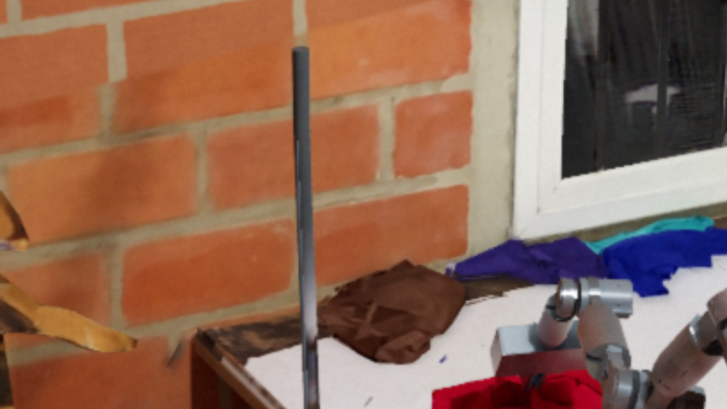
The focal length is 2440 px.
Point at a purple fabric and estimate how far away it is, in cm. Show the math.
Position in the image: (507, 258)
Edges: (455, 269), (600, 256)
Size in pixels = √((600 - 455)² + (269 - 256)²) = 146 px
Real size ≈ 25.2 cm
Distance from the camera = focal length · real size / size in pixels = 2440 · 25.2 / 146 = 421.2 cm
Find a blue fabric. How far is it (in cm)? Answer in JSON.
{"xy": [694, 248], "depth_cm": 416.3}
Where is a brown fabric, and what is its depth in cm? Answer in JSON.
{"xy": [391, 319], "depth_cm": 389.7}
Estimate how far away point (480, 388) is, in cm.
368.1
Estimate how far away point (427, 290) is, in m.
3.994
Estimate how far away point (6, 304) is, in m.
3.303
